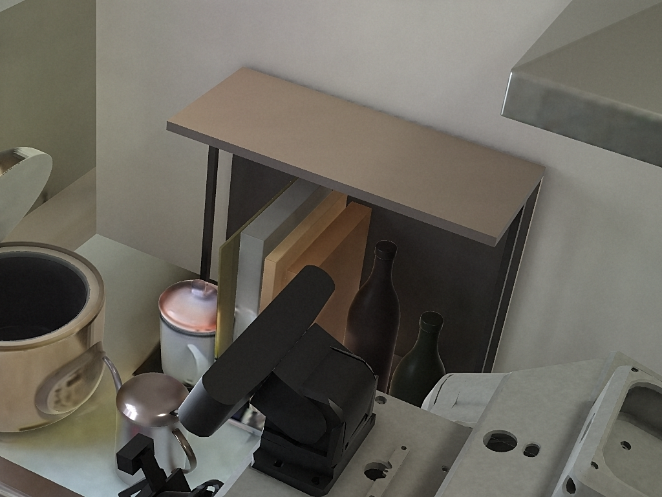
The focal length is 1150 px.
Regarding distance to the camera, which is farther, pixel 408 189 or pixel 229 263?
pixel 229 263

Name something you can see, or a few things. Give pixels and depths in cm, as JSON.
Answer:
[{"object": "pinkish lid", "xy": [176, 303], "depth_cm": 174.4}]

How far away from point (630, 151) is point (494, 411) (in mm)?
383

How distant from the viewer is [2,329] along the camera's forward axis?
1814 mm

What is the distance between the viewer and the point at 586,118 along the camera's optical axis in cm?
110.3

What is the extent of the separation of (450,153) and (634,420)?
2.901 ft

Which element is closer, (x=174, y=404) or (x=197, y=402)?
(x=197, y=402)

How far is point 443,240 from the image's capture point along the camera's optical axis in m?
1.783

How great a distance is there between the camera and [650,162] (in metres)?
1.097

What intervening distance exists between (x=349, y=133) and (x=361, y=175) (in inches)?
4.55

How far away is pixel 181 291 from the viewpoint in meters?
1.762

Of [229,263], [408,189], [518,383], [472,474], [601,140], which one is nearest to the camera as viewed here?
[472,474]

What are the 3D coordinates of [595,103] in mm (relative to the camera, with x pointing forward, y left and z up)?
(1092, -250, 138)

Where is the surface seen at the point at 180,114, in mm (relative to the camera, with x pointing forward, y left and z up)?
(1654, 216, 192)

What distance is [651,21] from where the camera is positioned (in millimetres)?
1109

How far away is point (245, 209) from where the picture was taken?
1.928 m

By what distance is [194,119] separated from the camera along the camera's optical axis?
1648 millimetres

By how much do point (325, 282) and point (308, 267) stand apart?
1.8cm
